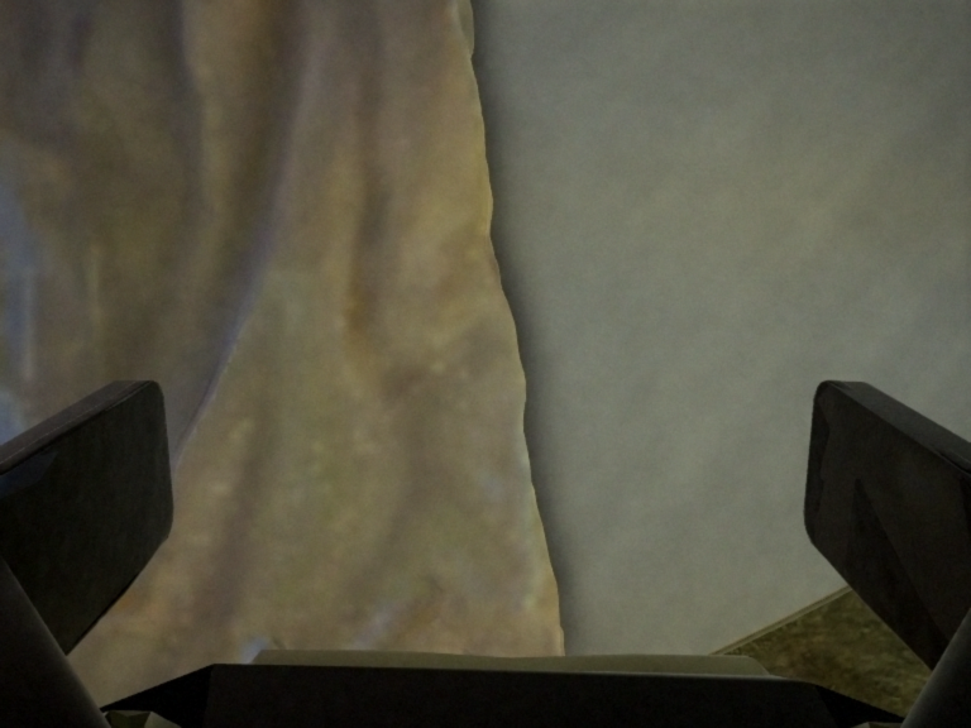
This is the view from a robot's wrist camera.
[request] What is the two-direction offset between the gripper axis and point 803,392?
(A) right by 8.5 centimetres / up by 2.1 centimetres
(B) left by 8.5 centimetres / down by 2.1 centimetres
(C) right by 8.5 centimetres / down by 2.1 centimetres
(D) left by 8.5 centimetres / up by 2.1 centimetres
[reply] C
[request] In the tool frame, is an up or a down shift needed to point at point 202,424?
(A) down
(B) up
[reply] A
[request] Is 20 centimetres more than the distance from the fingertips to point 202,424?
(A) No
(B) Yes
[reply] B
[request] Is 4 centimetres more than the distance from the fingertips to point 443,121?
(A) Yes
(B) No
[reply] B
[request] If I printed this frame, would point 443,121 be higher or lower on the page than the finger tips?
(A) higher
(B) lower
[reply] A
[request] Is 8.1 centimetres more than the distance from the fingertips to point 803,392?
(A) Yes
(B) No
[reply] B
